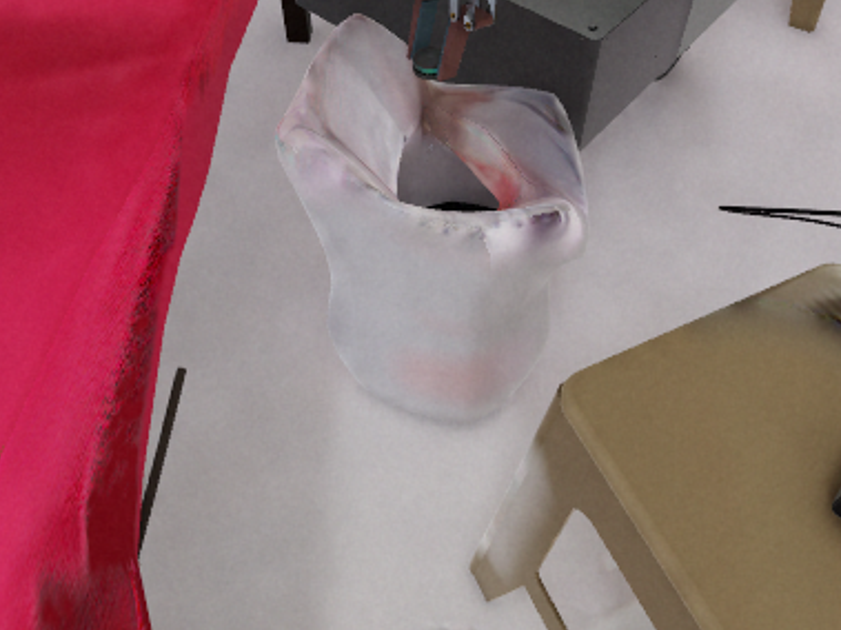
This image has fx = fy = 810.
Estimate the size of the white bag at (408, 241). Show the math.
Physical span ~ 39.9 cm
Endpoints: (352, 372), (477, 84)
Span in pixels = sqrt((477 - 352)**2 + (372 - 84)**2) = 314 px
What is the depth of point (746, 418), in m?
0.580
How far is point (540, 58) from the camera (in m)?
1.050
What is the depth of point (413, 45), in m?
0.756
